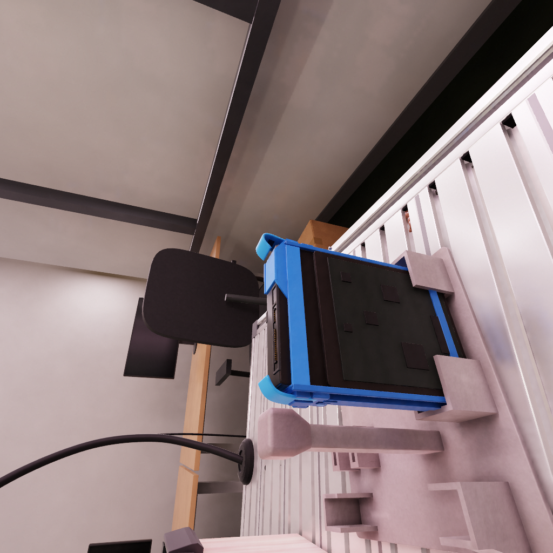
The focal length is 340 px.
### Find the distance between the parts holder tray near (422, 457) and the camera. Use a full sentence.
In camera coordinates, the parts holder tray near (422, 457) has a depth of 10.9 inches.

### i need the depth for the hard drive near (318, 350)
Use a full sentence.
The camera sees the hard drive near (318, 350) at a depth of 8.2 inches.

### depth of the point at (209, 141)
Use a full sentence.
The picture puts the point at (209, 141) at a depth of 70.8 inches.

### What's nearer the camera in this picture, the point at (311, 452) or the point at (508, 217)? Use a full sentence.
Comparing how far the point at (311, 452) and the point at (508, 217) are from the camera, the nearer is the point at (508, 217).

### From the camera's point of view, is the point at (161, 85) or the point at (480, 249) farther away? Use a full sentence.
Between the point at (480, 249) and the point at (161, 85), the more distant from the lens is the point at (161, 85).

